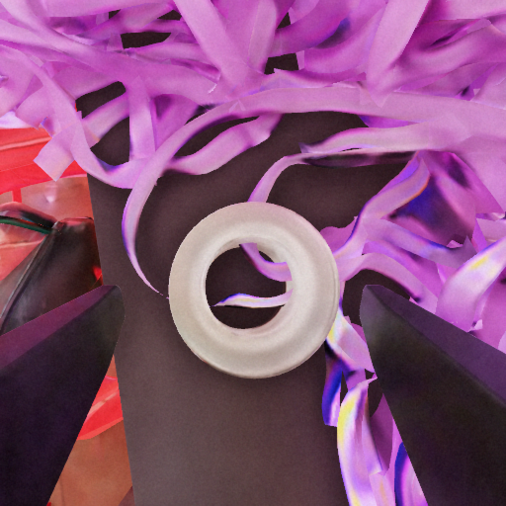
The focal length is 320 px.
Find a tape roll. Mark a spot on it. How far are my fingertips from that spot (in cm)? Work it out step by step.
Where the fingertips would meet: pixel (242, 302), depth ≈ 8.8 cm
Tape roll: pixel (294, 242), depth ≈ 9.1 cm
Ahead = object depth - fingertip depth = 9.1 - 8.8 = 0.3 cm
Right of the fingertips ≈ 1.5 cm
Down from the fingertips ≈ -1.6 cm
Distance = √(ahead² + right² + down²) = √(0.3² + 1.5² + (-1.6)²) = 2.2 cm
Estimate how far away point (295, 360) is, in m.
0.085
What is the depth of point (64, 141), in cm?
11.5
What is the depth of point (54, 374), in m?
0.060
